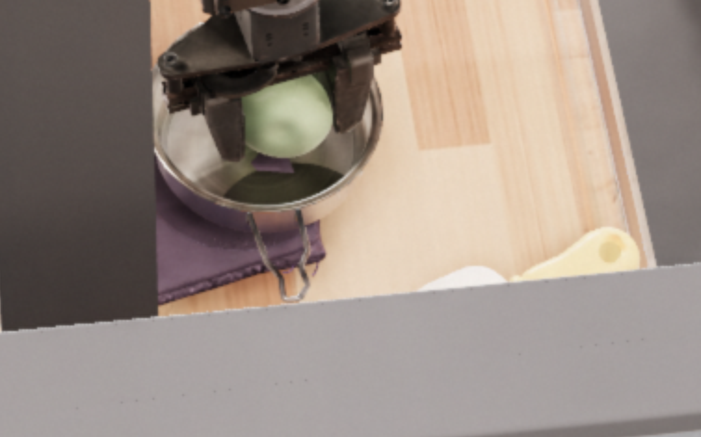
point (469, 348) depth:
1.58 metres
measured distance point (482, 428) to point (374, 62):
0.31 metres
point (179, 400) ↔ point (469, 348) distance:
0.10 metres
point (374, 62) vs point (482, 428) depth delta:
0.28 metres
larger camera distance point (575, 266) or point (179, 400):
Point (575, 266)
point (685, 52) z-depth:
2.59 metres
